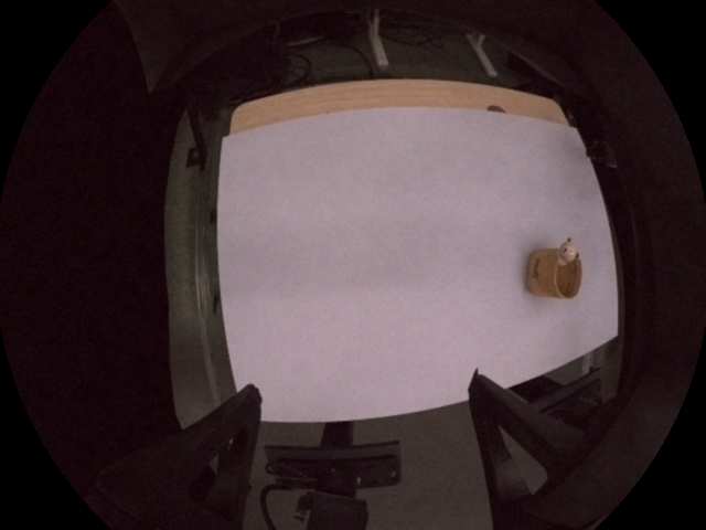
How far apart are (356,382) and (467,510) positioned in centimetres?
176.7

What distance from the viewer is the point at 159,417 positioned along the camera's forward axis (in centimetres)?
89.2

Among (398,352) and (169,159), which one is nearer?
(398,352)

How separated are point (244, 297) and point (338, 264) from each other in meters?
0.15

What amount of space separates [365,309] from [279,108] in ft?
1.32

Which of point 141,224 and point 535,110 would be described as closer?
point 535,110

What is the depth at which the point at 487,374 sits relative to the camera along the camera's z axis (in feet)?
1.07

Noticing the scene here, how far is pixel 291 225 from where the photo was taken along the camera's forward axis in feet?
1.16

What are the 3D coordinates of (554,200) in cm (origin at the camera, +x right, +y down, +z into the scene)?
(38.0, -12.2, 34.6)

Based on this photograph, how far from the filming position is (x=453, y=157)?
0.36 meters

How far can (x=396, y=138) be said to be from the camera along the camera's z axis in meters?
0.36

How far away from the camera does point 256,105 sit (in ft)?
1.31

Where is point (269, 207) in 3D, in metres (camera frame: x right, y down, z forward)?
(-0.128, -0.089, 0.358)

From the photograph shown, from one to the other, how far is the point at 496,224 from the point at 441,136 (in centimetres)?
17.3

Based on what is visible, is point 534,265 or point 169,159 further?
point 169,159

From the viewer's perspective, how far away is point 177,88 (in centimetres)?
104.5

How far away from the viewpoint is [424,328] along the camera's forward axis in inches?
13.25
